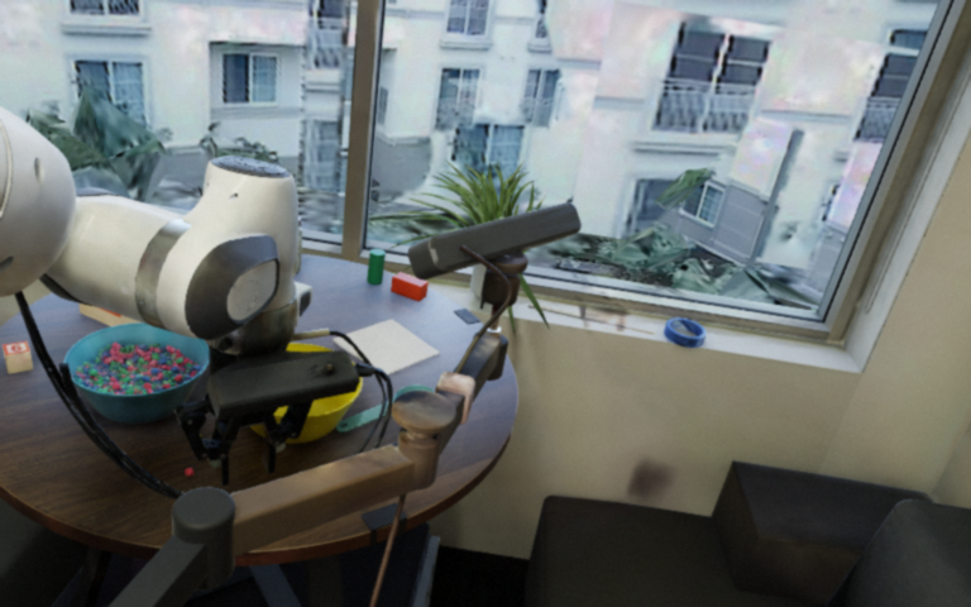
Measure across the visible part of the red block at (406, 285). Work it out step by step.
True span ≈ 6.7 cm
Edge pixels: (392, 280), (427, 293)
Span in pixels = √((427 - 392)² + (293 - 280)²) = 37 px
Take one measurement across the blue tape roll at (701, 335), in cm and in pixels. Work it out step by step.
True span ≈ 9.4 cm
Edge pixels: (665, 326), (704, 339)
Span in pixels = √((704 - 665)² + (339 - 326)²) = 41 px
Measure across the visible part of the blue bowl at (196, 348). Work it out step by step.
True span ≈ 16.8 cm
Edge pixels: (66, 354), (193, 389)
Span in pixels = √((193 - 66)² + (389 - 354)²) = 132 px
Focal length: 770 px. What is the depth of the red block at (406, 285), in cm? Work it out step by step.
Distance from the camera = focal length × true span / span in pixels = 770 × 6.7 / 37 = 139.4 cm
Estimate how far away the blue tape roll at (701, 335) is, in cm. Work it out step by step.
Distance from the camera = focal length × true span / span in pixels = 770 × 9.4 / 41 = 176.5 cm
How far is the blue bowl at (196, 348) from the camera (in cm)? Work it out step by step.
Distance from the camera = focal length × true span / span in pixels = 770 × 16.8 / 132 = 98.0 cm
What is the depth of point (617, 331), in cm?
183.5
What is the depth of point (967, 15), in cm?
157.9
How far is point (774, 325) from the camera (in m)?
1.937
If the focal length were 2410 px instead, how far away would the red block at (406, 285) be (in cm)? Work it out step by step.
Distance from the camera = focal length × true span / span in pixels = 2410 × 6.7 / 37 = 436.4 cm
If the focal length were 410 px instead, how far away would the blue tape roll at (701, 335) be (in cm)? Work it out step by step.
Distance from the camera = focal length × true span / span in pixels = 410 × 9.4 / 41 = 94.0 cm
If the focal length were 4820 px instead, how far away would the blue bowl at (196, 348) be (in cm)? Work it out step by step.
Distance from the camera = focal length × true span / span in pixels = 4820 × 16.8 / 132 = 613.5 cm
